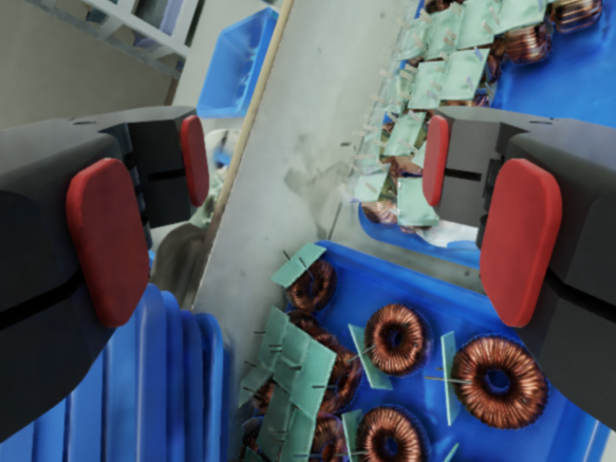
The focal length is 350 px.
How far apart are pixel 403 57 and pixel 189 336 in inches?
10.15

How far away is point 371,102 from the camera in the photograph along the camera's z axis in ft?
1.16

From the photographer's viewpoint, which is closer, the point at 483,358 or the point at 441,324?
the point at 483,358

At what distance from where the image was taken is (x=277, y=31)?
11.28 inches

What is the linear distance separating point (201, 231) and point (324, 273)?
21.1 cm

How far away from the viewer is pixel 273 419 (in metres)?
0.29

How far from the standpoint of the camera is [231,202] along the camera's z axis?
290 millimetres

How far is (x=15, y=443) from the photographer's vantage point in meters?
0.14

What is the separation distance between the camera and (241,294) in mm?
318

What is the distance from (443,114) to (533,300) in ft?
0.29

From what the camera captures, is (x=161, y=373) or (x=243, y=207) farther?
(x=243, y=207)

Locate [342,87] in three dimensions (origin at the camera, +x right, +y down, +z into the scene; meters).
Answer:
(0.033, -0.135, 0.328)

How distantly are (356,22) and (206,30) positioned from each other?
617 millimetres

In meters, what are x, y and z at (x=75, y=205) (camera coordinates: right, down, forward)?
(-0.041, -0.005, 0.064)

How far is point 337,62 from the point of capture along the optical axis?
31.8cm

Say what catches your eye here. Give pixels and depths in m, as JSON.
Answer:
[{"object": "choke", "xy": [523, 20], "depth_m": 0.211}, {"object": "inductor", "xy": [328, 368], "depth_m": 0.257}]

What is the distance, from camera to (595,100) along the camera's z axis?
0.21m

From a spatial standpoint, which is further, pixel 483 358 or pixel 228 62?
pixel 228 62
